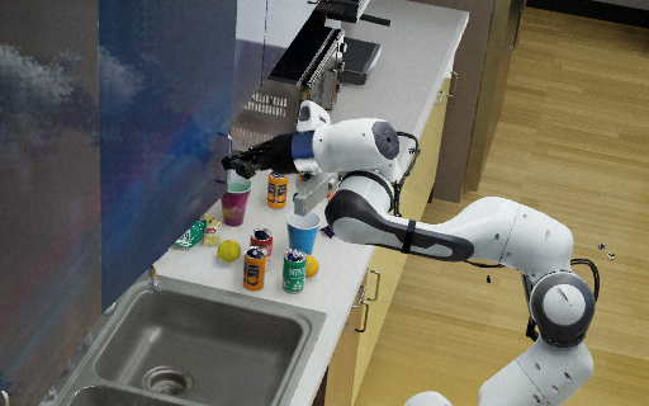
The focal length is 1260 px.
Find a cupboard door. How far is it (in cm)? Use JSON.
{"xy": [160, 51], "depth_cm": 202.0}
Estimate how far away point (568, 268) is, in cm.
217.2
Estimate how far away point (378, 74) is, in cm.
422.4
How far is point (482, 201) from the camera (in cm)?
218.7
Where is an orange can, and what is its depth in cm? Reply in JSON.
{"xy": [250, 275], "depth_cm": 311.0}
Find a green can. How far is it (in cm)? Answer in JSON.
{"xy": [289, 275], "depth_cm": 311.0}
